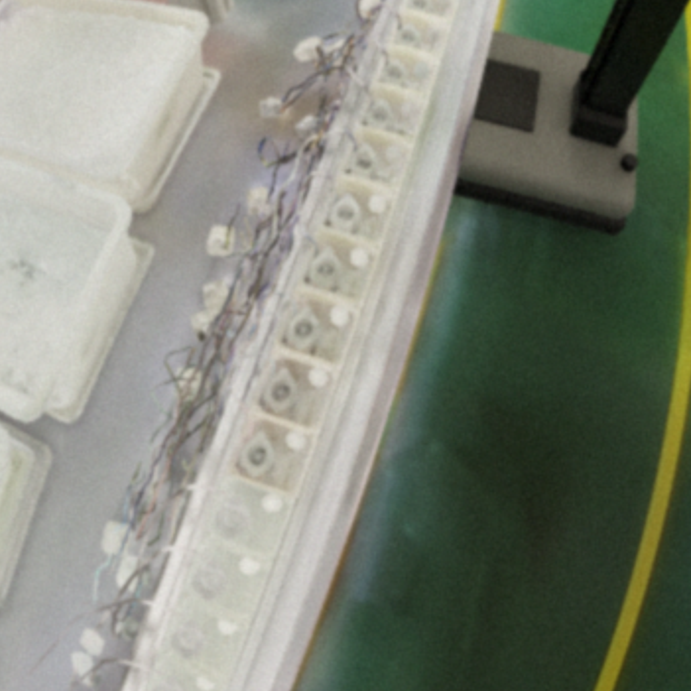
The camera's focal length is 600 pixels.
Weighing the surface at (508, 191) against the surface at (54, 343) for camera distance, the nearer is the surface at (54, 343).
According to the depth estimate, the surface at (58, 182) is 54 centimetres from the camera.
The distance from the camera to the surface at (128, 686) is 40 centimetres.
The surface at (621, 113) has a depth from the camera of 122 centimetres.
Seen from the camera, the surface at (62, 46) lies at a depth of 61 centimetres.
